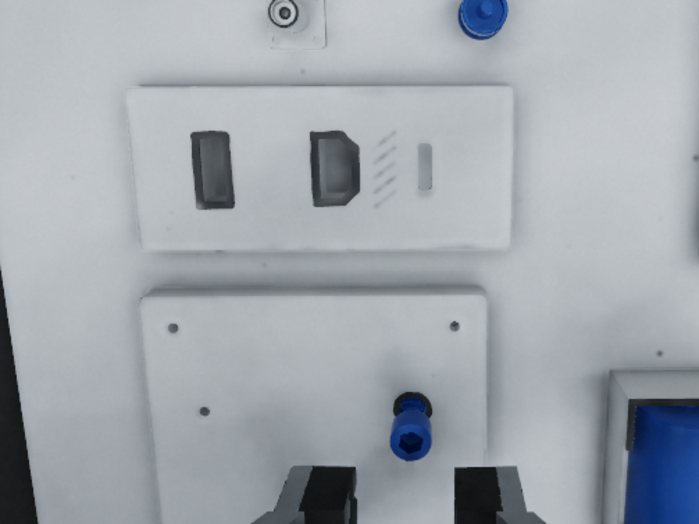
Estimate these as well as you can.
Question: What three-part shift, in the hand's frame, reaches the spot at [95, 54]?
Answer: 9.8cm to the left; 10.4cm up; 6.1cm forward

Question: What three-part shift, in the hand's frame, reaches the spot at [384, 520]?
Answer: 1.1cm to the left; 5.2cm down; 5.3cm forward

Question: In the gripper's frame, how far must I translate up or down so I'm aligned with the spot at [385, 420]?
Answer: 1.5cm down

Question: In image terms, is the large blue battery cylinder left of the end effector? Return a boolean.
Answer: False

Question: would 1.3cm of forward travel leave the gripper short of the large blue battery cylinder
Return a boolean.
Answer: True

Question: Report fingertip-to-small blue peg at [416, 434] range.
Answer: 4.1cm

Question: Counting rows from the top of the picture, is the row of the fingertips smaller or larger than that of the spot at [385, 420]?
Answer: Larger

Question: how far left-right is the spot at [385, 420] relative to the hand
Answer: 1.0cm to the left

